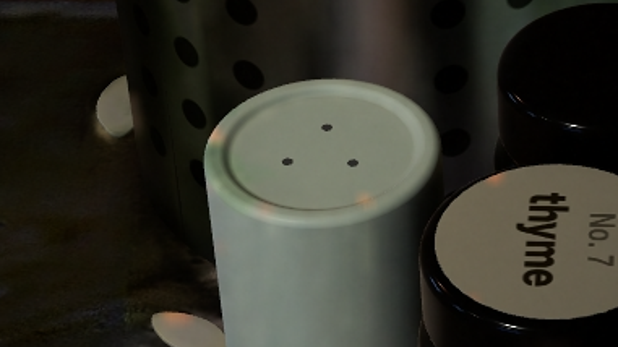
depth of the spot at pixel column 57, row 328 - 50.6 centimeters
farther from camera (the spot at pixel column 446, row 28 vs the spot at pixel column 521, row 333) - the spot at pixel column 446, row 28
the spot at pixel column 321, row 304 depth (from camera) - 39.5 centimeters
